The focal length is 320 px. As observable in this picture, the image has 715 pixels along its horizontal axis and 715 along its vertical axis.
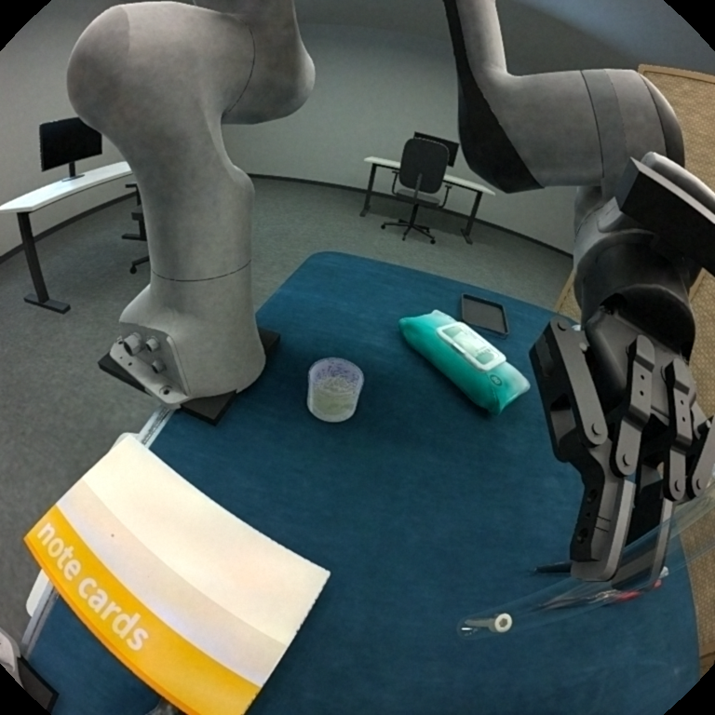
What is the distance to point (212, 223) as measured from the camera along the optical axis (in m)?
0.239

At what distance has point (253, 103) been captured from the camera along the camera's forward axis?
0.692 ft

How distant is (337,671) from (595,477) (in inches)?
9.04

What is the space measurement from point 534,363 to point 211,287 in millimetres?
268

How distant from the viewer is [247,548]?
176 mm

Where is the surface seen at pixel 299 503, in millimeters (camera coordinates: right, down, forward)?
(-54, 135, 278)

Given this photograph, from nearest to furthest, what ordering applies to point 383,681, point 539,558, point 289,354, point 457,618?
point 383,681, point 457,618, point 539,558, point 289,354

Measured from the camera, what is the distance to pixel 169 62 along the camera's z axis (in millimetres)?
118

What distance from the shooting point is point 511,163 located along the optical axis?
18.5 cm

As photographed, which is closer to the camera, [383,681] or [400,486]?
[383,681]

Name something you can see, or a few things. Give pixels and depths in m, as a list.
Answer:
- dark tray (489, 322): 0.612 m
- glass test tube (576, 595): 0.081 m

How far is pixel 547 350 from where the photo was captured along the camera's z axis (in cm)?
12.4

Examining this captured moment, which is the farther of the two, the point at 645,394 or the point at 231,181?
the point at 231,181

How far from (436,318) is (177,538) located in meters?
0.453

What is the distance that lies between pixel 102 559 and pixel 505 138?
394 mm

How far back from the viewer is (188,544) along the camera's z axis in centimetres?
16.7

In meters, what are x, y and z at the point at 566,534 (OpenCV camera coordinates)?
(0.238, 0.202, 0.277)

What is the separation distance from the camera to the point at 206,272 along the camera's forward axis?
10.37 inches
